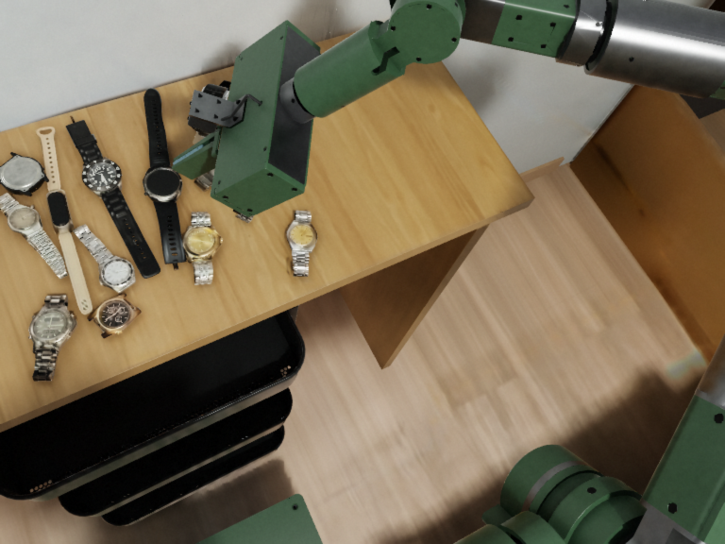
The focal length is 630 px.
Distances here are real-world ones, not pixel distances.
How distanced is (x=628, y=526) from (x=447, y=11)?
382 mm

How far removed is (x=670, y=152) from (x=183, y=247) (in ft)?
4.46

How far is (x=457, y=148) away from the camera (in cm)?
87.9

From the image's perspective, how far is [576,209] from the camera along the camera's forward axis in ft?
6.28

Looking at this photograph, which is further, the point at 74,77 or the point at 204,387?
the point at 204,387

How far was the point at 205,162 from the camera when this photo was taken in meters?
0.60

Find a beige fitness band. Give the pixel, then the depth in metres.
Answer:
(59,215), 0.731 metres

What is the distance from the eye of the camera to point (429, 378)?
161.9 centimetres

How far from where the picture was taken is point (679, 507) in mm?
420

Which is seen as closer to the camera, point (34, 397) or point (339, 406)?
point (34, 397)

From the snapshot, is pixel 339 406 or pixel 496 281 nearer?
pixel 339 406

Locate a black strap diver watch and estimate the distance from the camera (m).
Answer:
[97, 176], 0.760 m

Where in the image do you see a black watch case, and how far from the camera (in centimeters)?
(27, 180), 74.3 centimeters

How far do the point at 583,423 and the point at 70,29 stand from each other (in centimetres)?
145.1

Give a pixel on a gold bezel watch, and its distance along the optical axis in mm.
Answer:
(193, 243), 741 mm

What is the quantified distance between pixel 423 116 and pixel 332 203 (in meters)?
0.20

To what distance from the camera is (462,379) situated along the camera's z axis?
163.1 centimetres

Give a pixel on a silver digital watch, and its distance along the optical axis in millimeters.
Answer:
(48, 336), 664 millimeters

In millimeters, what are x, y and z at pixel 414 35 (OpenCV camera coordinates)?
(37, -166, 443)

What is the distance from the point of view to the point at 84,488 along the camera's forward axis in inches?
41.57

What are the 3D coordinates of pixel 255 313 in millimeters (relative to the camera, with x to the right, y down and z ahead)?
(-124, 48, 734)

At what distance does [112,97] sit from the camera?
824 millimetres

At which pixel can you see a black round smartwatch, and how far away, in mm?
(165,195), 763 mm
